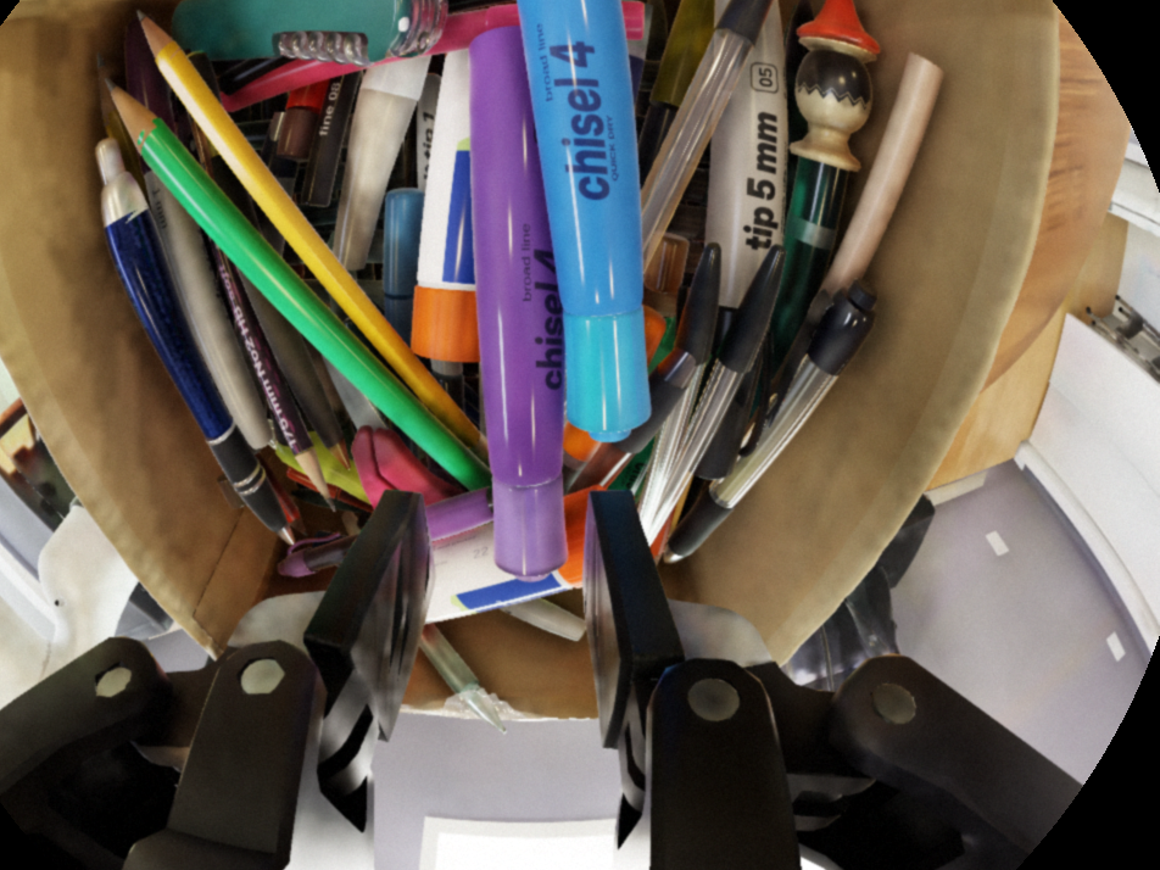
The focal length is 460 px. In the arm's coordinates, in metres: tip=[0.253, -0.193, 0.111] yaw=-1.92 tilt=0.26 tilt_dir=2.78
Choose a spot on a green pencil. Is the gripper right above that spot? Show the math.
Green pencil: pixel (373, 377)
Where the gripper would land: (512, 478)
Error right in the picture ≈ -0.035 m
Error up in the picture ≈ 0.011 m
Picture right, in the arm's axes = (cos(yaw), sin(yaw)) = (cos(-1.92), sin(-1.92)) = (-0.342, -0.940)
Picture up, in the arm's axes = (-sin(yaw), cos(yaw)) = (0.940, -0.342)
Move = error right × picture right + error up × picture up = -0.035 × (-0.342, -0.940) + 0.011 × (0.940, -0.342) = (0.022, 0.029) m
New position = tip + move = (0.253, -0.193) + (0.022, 0.029) = (0.275, -0.164) m
Distance to move = √(0.022² + 0.029²) = 0.036 m
Lined up (within 0.02 m)? 0.036 ≥ 0.02, so no
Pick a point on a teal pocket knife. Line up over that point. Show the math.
Teal pocket knife: pixel (267, 14)
Where the gripper would land: (512, 478)
Error right in the picture ≈ -0.052 m
Error up in the picture ≈ 0.100 m
Picture right, in the arm's axes = (cos(yaw), sin(yaw)) = (cos(-1.92), sin(-1.92)) = (-0.342, -0.940)
Picture up, in the arm's axes = (-sin(yaw), cos(yaw)) = (0.940, -0.342)
Move = error right × picture right + error up × picture up = -0.052 × (-0.342, -0.940) + 0.100 × (0.940, -0.342) = (0.112, 0.015) m
New position = tip + move = (0.253, -0.193) + (0.112, 0.015) = (0.365, -0.178) m
Distance to move = √(0.112² + 0.015²) = 0.113 m
Already lined up (within 0.02 m)? 0.113 ≥ 0.02, so no
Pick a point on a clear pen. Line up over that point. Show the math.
Clear pen: pixel (752, 1)
Where the gripper would land: (512, 478)
Error right in the picture ≈ 0.043 m
Error up in the picture ≈ 0.095 m
Picture right, in the arm's axes = (cos(yaw), sin(yaw)) = (cos(-1.92), sin(-1.92)) = (-0.342, -0.940)
Picture up, in the arm's axes = (-sin(yaw), cos(yaw)) = (0.940, -0.342)
Move = error right × picture right + error up × picture up = 0.043 × (-0.342, -0.940) + 0.095 × (0.940, -0.342) = (0.075, -0.073) m
New position = tip + move = (0.253, -0.193) + (0.075, -0.073) = (0.328, -0.266) m
Distance to move = √(0.075² + (-0.073)²) = 0.105 m
Already lined up (within 0.02 m)? 0.105 ≥ 0.02, so no
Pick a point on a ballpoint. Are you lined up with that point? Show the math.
Ballpoint: pixel (143, 246)
Where the gripper would land: (512, 478)
Error right in the picture ≈ -0.091 m
Error up in the picture ≈ 0.053 m
Picture right, in the arm's axes = (cos(yaw), sin(yaw)) = (cos(-1.92), sin(-1.92)) = (-0.342, -0.940)
Picture up, in the arm's axes = (-sin(yaw), cos(yaw)) = (0.940, -0.342)
Move = error right × picture right + error up × picture up = -0.091 × (-0.342, -0.940) + 0.053 × (0.940, -0.342) = (0.081, 0.067) m
New position = tip + move = (0.253, -0.193) + (0.081, 0.067) = (0.334, -0.126) m
Distance to move = √(0.081² + 0.067²) = 0.105 m
Lined up (within 0.02 m)? 0.105 ≥ 0.02, so no
